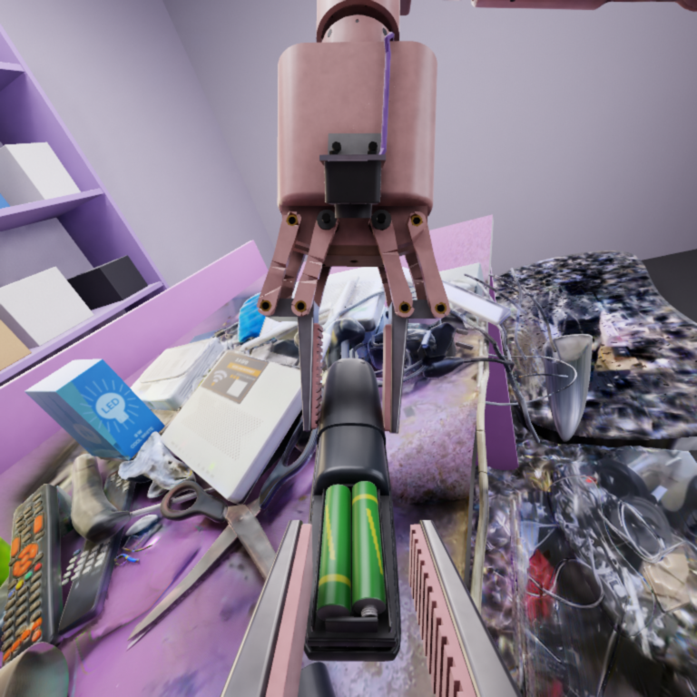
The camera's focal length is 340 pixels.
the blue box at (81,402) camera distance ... 0.37 meters
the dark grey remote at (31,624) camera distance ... 0.28 meters
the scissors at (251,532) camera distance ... 0.29 meters
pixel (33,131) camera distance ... 1.25 meters
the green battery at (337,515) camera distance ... 0.12 meters
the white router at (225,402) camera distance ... 0.39 meters
